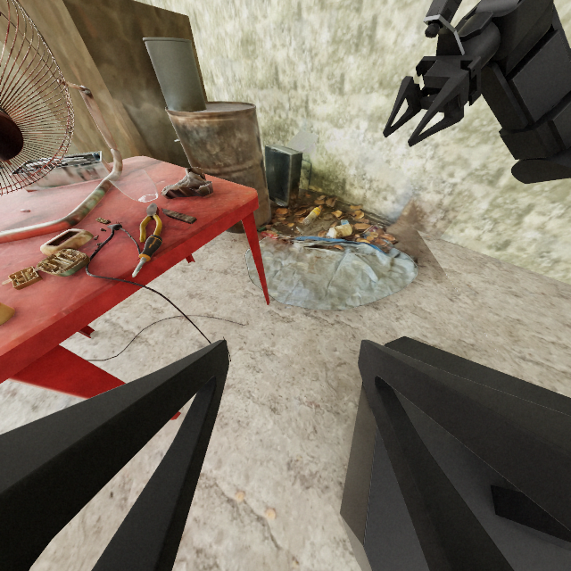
The distance from the camera to the dark grey electric cable located at (108, 239) comes out to 41.1 cm.
Between the crumpled grey rag located at (188, 185) and pixel (133, 468), the greater distance from the camera belongs to pixel (133, 468).
The range from the camera to pixel (231, 192) is 58.2 cm.
The range from the camera to pixel (408, 222) is 158.3 cm.
Measured from the camera, pixel (419, 206) is 146.2 cm away.
The distance from the crumpled grey rag located at (188, 185) to the dark grey electric cable located at (108, 239) is 25.6 cm.
In this photo, of pixel (185, 260) and pixel (13, 290), the more distant one is pixel (185, 260).
